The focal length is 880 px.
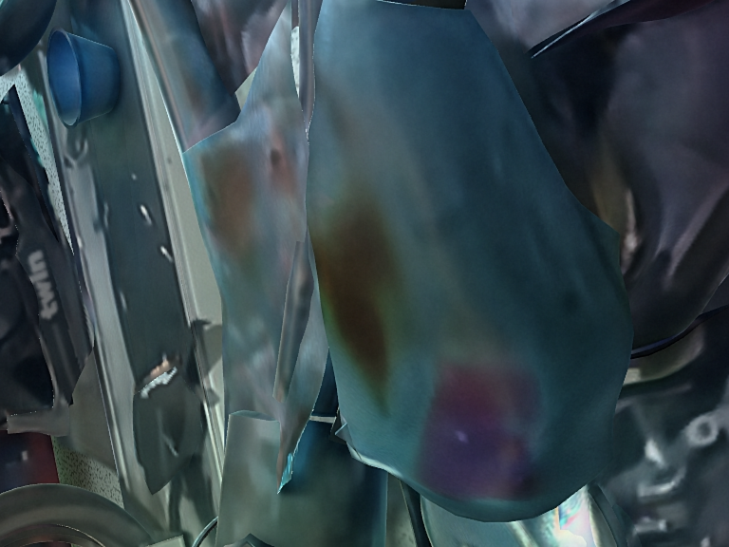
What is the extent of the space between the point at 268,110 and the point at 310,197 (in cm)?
4.8

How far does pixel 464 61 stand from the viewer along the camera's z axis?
0.638 feet

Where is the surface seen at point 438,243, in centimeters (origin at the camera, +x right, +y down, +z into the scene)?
(1.5, -0.6, 18.2)

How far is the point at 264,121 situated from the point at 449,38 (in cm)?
6.7

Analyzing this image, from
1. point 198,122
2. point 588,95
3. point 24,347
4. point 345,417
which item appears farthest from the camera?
point 24,347

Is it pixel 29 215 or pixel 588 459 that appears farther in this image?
pixel 29 215

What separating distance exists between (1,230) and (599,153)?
61.61 inches

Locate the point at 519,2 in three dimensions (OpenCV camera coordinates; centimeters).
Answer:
(4.1, -7.2, 23.4)

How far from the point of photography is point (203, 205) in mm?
280

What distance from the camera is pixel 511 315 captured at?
0.178 m

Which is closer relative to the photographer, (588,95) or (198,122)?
(588,95)

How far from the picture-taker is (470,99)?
191mm

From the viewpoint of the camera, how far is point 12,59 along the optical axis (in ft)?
5.801

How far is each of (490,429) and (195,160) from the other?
0.148 metres

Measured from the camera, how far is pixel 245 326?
260 mm

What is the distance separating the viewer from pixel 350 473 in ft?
0.746

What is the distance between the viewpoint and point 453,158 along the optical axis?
0.185 m

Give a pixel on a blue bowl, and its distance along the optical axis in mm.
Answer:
[76,92], 1823 mm
